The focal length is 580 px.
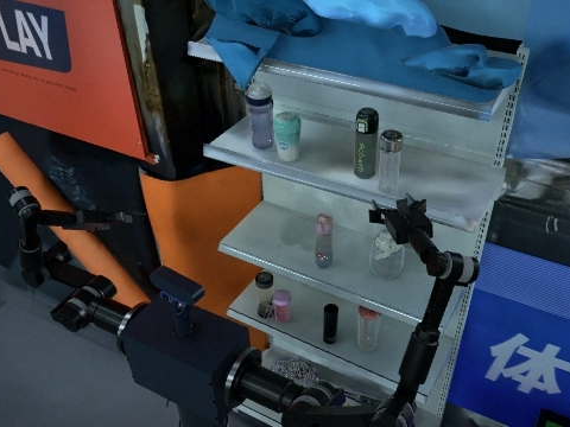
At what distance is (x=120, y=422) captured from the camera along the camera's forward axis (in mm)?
2848

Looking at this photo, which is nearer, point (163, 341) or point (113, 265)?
point (163, 341)

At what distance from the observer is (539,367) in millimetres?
2242

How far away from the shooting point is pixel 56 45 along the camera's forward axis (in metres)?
2.118

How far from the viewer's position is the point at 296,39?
5.347 ft

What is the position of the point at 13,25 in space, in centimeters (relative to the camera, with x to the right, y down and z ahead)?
(-98.8, -68.6, 217.5)

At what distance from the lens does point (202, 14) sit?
82.40 inches

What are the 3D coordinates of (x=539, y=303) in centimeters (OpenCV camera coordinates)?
(92.8, 32.7, 208.4)

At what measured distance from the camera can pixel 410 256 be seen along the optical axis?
2.151 metres

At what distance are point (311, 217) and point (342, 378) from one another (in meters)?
0.946

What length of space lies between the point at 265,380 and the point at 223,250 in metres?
0.787

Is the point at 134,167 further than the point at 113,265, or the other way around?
the point at 113,265

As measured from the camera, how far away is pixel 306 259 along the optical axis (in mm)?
2157

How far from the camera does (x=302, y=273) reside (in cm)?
209.9

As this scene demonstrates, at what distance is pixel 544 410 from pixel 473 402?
0.316 m

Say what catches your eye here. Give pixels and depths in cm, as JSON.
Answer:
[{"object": "clear wide bottle", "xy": [388, 267], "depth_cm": 200.7}, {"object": "purple bottle", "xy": [255, 99], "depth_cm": 182.0}, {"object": "pink container", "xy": [284, 300], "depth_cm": 232.8}, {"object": "teal cup", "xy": [291, 134], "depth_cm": 180.8}]

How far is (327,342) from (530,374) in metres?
0.824

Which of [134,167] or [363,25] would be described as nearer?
[363,25]
